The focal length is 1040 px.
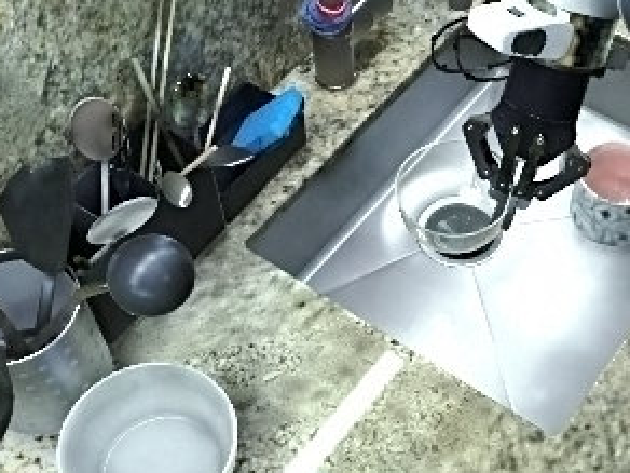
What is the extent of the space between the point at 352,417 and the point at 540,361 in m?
0.299

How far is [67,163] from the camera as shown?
0.943m

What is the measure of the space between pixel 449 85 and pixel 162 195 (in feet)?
1.610

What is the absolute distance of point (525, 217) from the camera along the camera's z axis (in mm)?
1306

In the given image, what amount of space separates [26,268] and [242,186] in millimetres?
245

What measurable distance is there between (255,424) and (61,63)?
14.62 inches

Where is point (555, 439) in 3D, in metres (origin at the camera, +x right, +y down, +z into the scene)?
(0.223, 0.189, 0.946)

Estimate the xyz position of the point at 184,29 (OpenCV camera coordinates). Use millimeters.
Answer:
(-130, -208, 1062)

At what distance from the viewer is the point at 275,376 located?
3.313ft

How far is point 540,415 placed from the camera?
3.712 feet

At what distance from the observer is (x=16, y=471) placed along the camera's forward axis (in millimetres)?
971

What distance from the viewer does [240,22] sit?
113.3 cm

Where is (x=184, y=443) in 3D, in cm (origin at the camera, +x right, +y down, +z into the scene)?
(-12.0, 19.2, 96.9)

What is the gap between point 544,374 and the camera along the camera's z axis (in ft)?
3.815

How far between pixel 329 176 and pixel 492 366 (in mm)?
288

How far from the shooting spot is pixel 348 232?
51.28 inches

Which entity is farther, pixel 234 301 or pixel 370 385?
pixel 234 301

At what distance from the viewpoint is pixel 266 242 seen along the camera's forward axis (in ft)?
3.788

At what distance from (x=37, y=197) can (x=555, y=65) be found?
456mm
